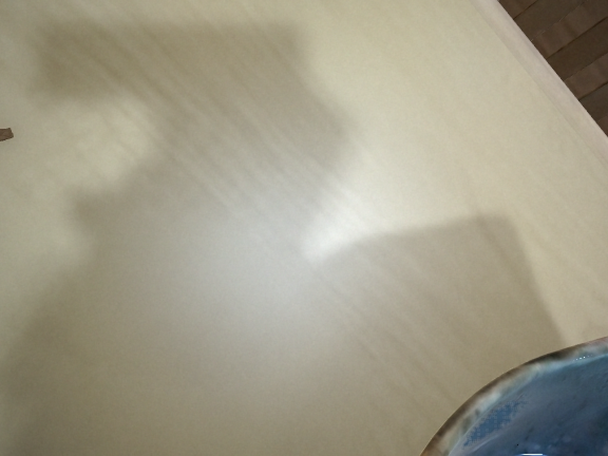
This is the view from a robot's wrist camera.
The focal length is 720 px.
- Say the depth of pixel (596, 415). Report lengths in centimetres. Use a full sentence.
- Measured from the camera, pixel (596, 415) is 20.2 centimeters away.
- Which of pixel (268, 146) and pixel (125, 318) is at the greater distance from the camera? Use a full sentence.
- Out of pixel (268, 146) and pixel (125, 318), the one further from the camera is pixel (268, 146).
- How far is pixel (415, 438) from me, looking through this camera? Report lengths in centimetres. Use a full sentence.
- From the look of it, pixel (415, 438) is 30.1 centimeters from the camera.
